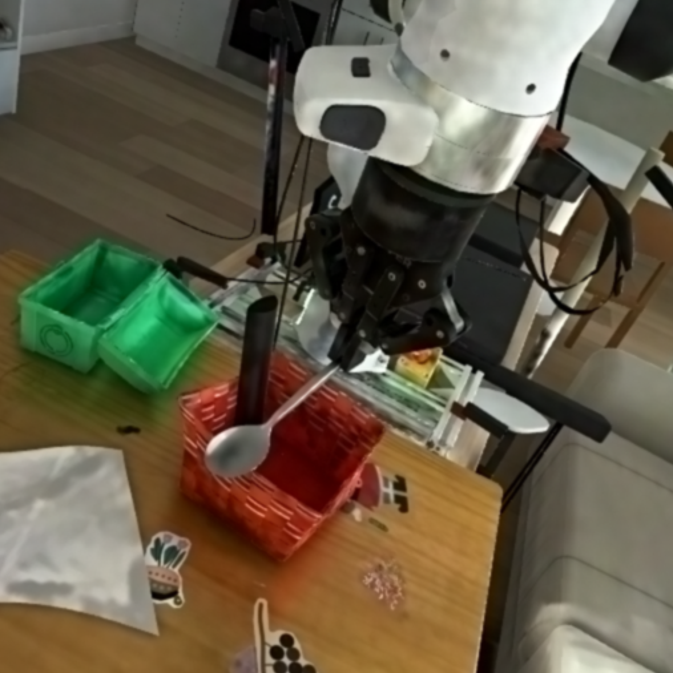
the paper towel at [53, 502] → the green box at [85, 309] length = 25.2 cm
the green box at [85, 309] camera range = 74.4 cm
the black remote at [261, 351] distance from viewpoint = 59.7 cm
the steel spoon at [242, 456] z distance from camera = 47.3 cm
estimated depth of the paper towel at [53, 502] = 55.3 cm
lens-to-point [277, 490] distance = 53.2 cm
